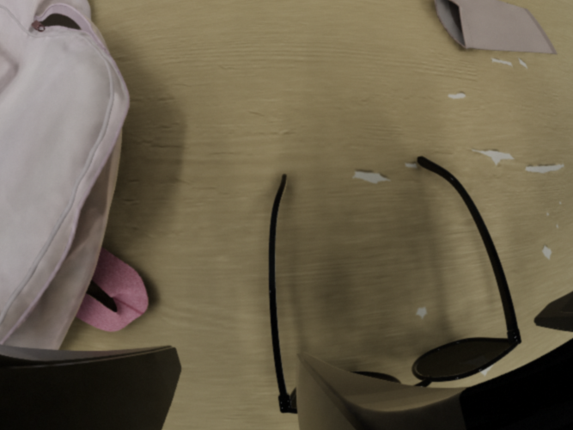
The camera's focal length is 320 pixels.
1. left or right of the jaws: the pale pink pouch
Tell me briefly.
Right, no doubt.
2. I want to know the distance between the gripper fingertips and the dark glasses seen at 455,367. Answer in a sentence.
I estimate 14.2 centimeters.
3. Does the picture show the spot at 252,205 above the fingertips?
Yes.
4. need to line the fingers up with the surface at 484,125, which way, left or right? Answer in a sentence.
It's right for the surface at 484,125.
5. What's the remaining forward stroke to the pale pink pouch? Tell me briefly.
25.6 centimeters or so.
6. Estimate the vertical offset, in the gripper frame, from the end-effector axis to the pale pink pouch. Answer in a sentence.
Go 17.1 centimeters up.
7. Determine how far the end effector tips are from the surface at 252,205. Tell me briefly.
About 13.9 centimeters straight-line.
